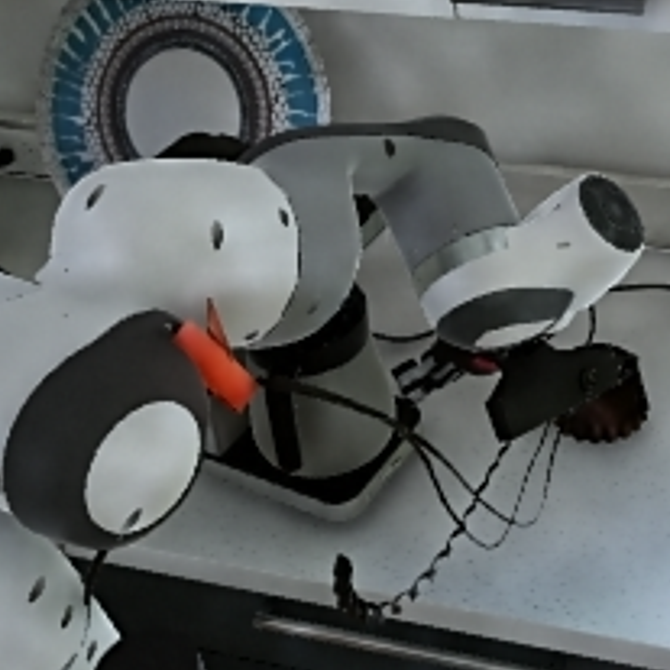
the point at (x=263, y=425) depth = 1.4 m
distance from camera to the point at (x=500, y=186) = 1.0 m
nearer of the point at (x=263, y=564) and the point at (x=241, y=50) = the point at (x=263, y=564)
distance from camera to the point at (x=503, y=390) = 1.1 m
camera proximity the point at (x=254, y=260) vs the point at (x=451, y=406) = the point at (x=254, y=260)
